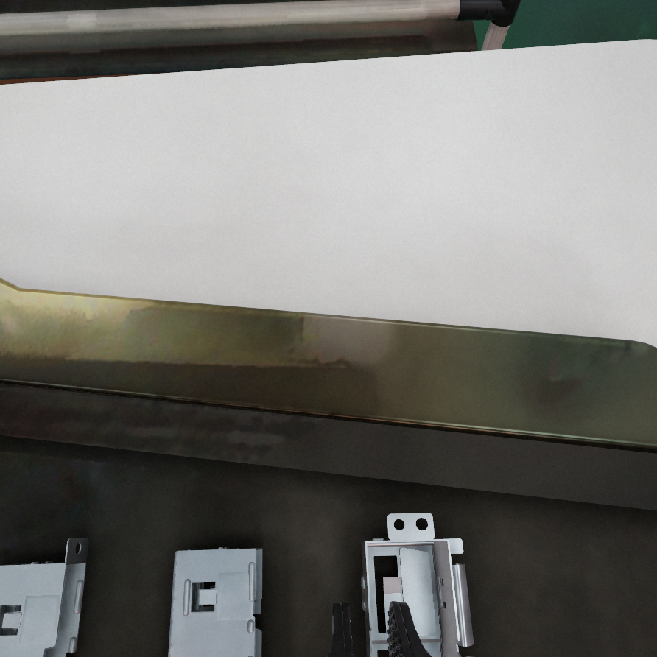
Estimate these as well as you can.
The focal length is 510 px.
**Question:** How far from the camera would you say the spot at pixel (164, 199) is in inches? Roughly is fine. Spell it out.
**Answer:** eleven inches

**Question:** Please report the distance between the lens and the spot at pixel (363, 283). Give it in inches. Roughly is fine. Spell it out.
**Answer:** eleven inches

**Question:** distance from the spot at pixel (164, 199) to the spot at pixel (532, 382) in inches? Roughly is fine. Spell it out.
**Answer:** eight inches

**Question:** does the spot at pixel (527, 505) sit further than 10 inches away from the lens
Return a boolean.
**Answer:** false

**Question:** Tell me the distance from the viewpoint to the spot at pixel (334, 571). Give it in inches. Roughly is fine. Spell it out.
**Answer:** seven inches

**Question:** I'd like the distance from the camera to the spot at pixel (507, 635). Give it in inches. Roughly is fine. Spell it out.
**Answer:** seven inches

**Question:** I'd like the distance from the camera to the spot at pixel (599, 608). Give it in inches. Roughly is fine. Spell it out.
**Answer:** seven inches

